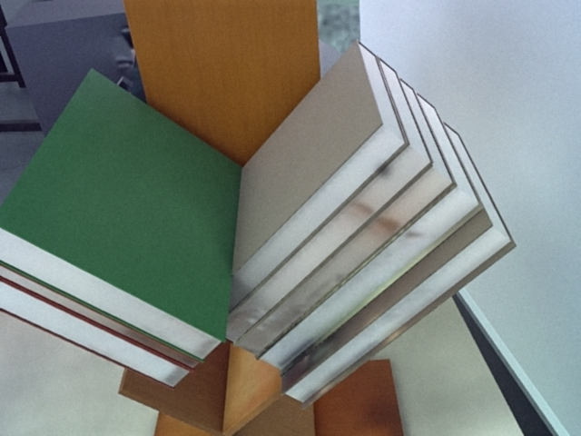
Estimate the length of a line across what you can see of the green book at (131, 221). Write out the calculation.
Real size ≈ 16.8 cm
Edge pixels: (33, 157), (230, 286)
Size in pixels = √((230 - 33)² + (286 - 157)²) = 235 px
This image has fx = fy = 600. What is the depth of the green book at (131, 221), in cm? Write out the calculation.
Distance from the camera = focal length × real size / size in pixels = 600 × 16.8 / 235 = 42.9 cm
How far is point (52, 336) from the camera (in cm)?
91.8
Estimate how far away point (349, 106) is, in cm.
45.4
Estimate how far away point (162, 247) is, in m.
0.44
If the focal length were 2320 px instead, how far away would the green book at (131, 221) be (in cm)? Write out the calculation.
Distance from the camera = focal length × real size / size in pixels = 2320 × 16.8 / 235 = 165.9 cm
